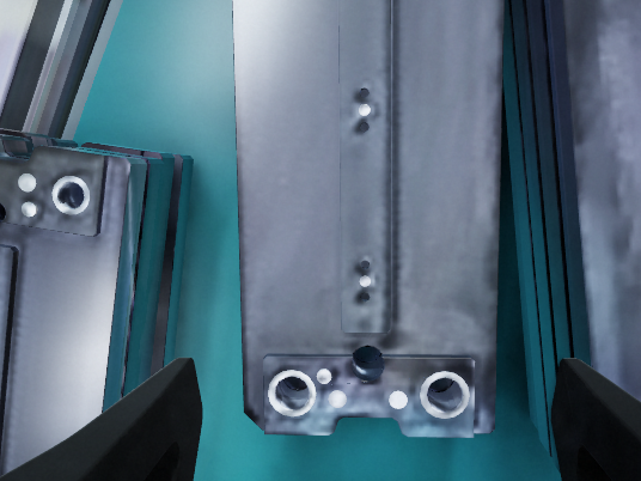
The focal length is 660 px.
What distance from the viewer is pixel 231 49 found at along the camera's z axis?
0.182m

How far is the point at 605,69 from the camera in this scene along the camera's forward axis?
11.6cm

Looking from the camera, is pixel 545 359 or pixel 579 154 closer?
pixel 579 154

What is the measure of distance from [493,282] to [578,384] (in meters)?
0.035

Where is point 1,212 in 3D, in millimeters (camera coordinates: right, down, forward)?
(-69, -6, 144)

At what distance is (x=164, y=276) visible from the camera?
0.179 metres

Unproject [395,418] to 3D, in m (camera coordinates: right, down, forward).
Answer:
(0.015, 0.037, 0.136)

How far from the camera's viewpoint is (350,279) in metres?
0.134

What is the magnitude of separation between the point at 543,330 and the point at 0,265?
12.2 centimetres

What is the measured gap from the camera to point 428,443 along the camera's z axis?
19.1 centimetres

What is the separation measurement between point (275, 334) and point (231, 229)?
0.057 m

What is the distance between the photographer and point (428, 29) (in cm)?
12.9

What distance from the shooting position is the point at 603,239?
0.119m

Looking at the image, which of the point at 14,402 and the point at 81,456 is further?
the point at 14,402

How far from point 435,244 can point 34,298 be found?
0.086 m

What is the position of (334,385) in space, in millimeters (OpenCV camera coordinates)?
(3, 30, 136)

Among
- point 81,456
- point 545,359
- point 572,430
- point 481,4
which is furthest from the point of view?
point 545,359

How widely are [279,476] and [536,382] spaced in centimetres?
8.0

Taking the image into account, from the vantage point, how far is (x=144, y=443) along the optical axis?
0.092 metres

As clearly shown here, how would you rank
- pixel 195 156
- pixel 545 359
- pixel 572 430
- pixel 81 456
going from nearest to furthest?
pixel 81 456
pixel 572 430
pixel 545 359
pixel 195 156

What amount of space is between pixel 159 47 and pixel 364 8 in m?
0.077

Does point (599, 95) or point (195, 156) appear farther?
point (195, 156)

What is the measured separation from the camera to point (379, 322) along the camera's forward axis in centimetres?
13.4
